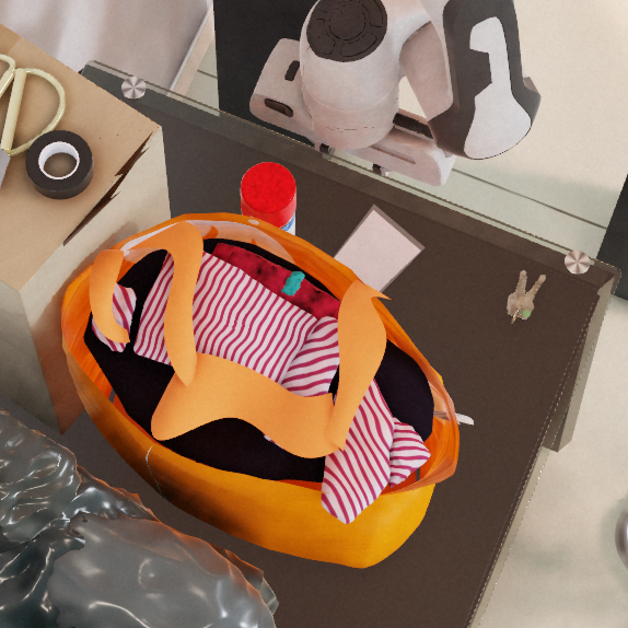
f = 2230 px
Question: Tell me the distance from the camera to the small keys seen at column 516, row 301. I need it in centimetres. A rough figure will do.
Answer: 219 centimetres.

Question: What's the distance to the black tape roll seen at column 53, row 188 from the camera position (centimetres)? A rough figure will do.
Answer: 176 centimetres.

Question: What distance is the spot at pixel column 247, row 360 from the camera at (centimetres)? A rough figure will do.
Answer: 181 centimetres.

